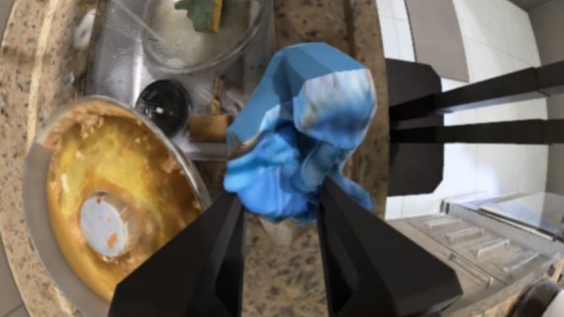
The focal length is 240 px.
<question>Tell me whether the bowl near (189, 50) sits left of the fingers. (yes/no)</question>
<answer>yes</answer>
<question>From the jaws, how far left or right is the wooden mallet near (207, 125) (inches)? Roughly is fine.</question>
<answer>4 left</answer>
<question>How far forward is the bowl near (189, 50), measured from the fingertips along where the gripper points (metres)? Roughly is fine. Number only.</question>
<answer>0.34</answer>
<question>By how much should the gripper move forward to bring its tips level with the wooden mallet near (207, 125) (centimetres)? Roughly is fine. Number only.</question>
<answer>26</answer>
